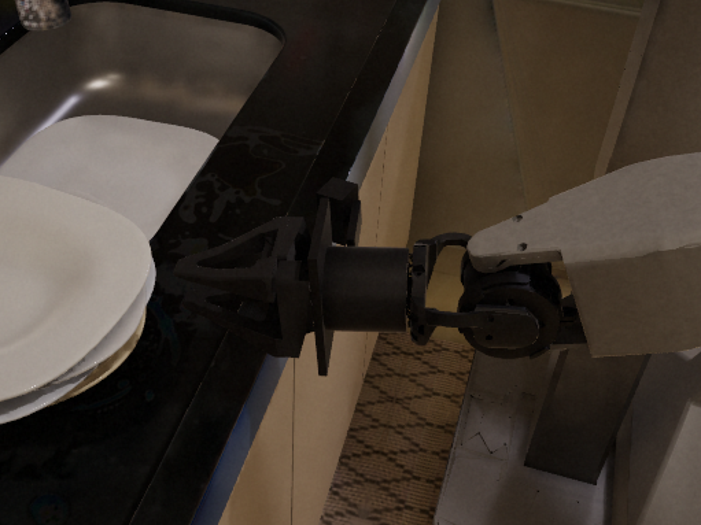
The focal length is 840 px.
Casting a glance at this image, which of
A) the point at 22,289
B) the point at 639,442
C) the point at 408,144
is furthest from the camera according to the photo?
the point at 408,144

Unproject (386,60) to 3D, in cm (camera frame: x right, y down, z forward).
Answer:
(4.3, -24.2, 100.3)

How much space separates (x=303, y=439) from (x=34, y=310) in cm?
52.6

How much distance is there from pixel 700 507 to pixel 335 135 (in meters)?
0.77

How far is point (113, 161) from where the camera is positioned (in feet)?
3.61

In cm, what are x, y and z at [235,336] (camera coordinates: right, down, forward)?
(-9.0, 5.8, 66.2)

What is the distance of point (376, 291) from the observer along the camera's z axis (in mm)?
535

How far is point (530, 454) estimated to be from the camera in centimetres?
139.9

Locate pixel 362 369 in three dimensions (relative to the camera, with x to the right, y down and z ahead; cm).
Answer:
(2.4, 20.5, 161.5)

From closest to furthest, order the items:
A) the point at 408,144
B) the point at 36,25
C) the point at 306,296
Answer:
the point at 306,296 < the point at 36,25 < the point at 408,144

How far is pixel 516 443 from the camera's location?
1.45 m

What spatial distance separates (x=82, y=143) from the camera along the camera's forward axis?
1.11 m

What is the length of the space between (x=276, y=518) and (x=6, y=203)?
522 millimetres

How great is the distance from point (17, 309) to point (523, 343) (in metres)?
0.38

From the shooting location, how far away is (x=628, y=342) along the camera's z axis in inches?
20.52

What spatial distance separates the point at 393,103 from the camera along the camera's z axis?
3.344ft

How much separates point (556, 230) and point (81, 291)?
352mm

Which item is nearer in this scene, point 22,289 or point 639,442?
point 22,289

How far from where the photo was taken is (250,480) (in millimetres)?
831

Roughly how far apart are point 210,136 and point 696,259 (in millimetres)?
769

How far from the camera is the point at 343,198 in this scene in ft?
2.01

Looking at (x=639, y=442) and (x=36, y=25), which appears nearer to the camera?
(x=36, y=25)

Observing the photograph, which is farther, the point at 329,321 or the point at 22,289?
the point at 22,289
